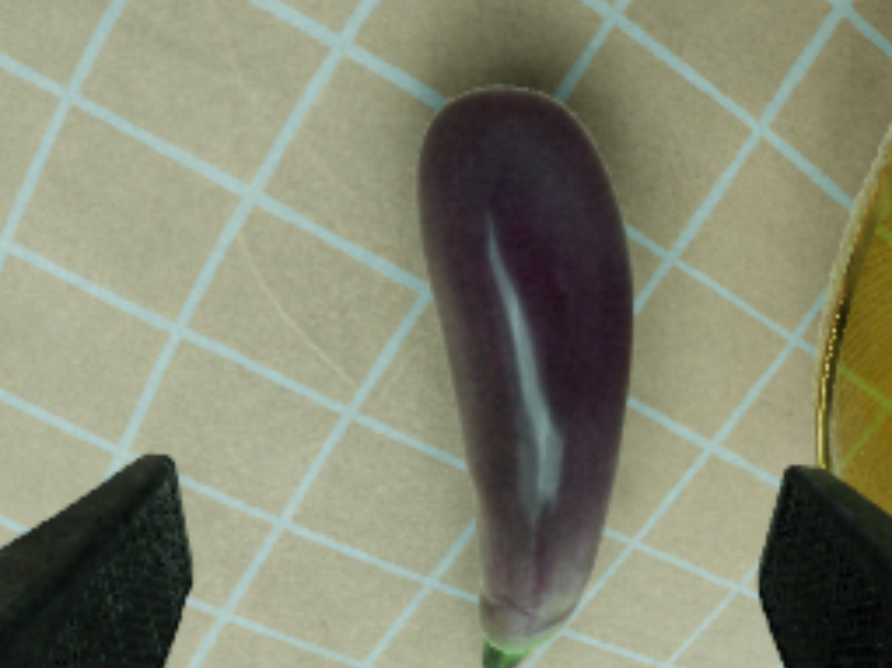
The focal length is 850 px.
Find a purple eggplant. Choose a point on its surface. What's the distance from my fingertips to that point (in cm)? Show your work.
Where the fingertips would meet: pixel (483, 520), depth ≈ 11.9 cm
Purple eggplant: pixel (557, 396), depth ≈ 17.1 cm
Forward = object depth - fingertip depth = 17.1 - 11.9 = 5.2 cm
Right of the fingertips ≈ 1.6 cm
Down from the fingertips ≈ -1.4 cm
Distance = √(forward² + right² + down²) = √(5.2² + 1.6² + (-1.4)²) = 5.6 cm
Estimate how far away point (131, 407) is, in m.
0.203
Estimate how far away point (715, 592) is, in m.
0.263
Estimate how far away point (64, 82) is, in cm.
16.8
